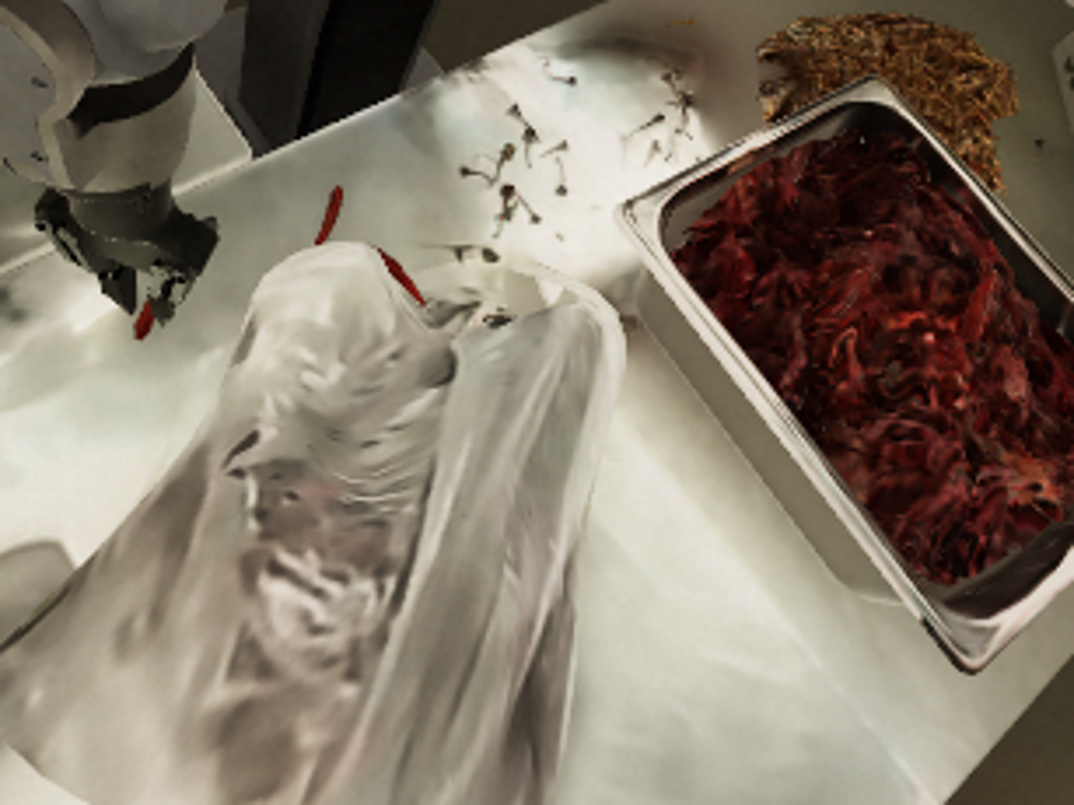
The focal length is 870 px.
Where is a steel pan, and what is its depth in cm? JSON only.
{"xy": [690, 334], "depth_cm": 57.9}
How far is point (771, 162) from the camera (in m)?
0.59
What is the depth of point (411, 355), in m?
0.50
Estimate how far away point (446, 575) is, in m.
0.39
